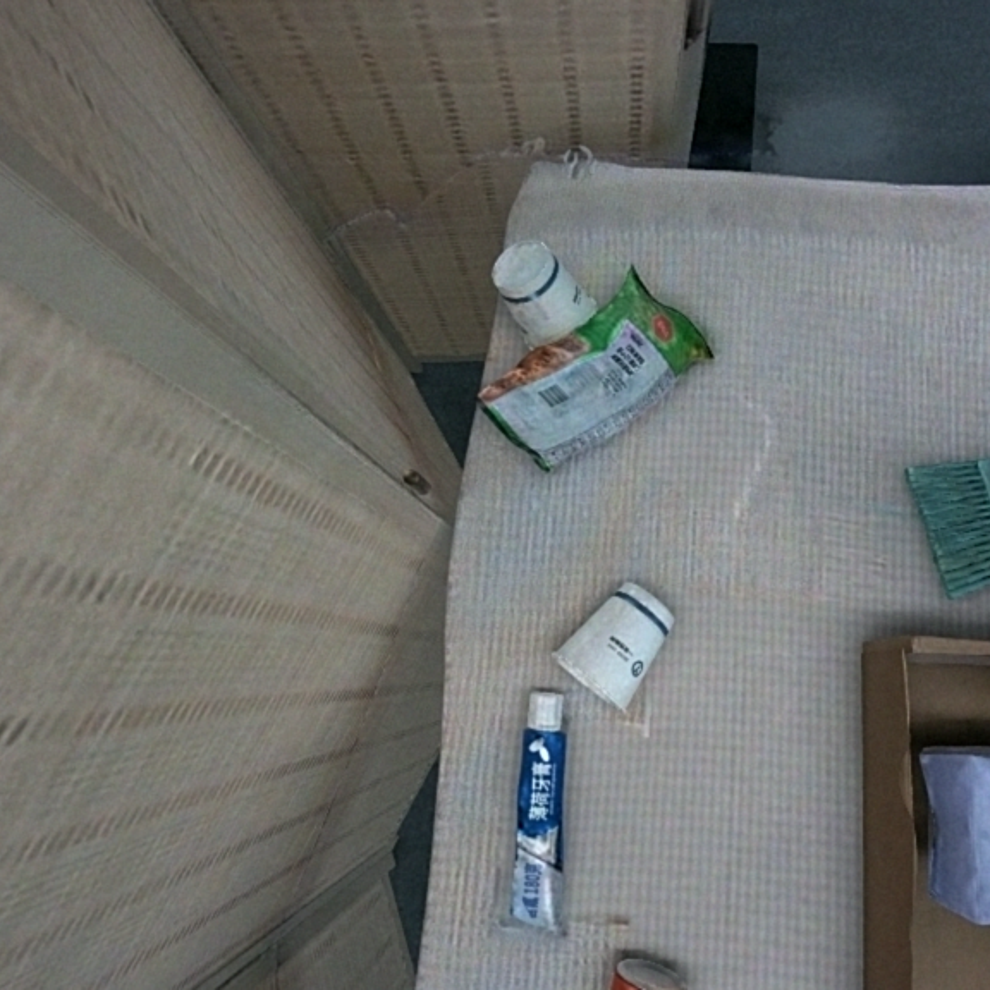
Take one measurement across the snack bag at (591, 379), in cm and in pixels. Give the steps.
Actual size ~ 19.7 cm
Edge pixels: (515, 444), (675, 309)
Size in the image = sqrt((675 - 515)**2 + (444 - 309)**2) = 209 px
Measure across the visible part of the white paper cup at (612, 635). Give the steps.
Actual size ~ 6.1 cm
Edge pixels: (591, 617), (649, 666)
Size in the image = sqrt((649 - 591)**2 + (666 - 617)**2) = 76 px
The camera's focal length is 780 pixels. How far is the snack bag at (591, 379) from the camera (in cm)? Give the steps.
Depth = focal length * actual size / size in the image = 780 * 19.7 / 209 = 73.5 cm
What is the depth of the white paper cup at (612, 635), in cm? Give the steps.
Depth = focal length * actual size / size in the image = 780 * 6.1 / 76 = 62.6 cm
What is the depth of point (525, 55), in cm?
76.9
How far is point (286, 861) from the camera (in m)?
0.798
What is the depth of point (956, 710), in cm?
65.3
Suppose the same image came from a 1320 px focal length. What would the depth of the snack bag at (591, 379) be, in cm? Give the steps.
Depth = focal length * actual size / size in the image = 1320 * 19.7 / 209 = 124.4 cm
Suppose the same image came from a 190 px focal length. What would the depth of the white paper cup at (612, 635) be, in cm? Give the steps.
Depth = focal length * actual size / size in the image = 190 * 6.1 / 76 = 15.2 cm
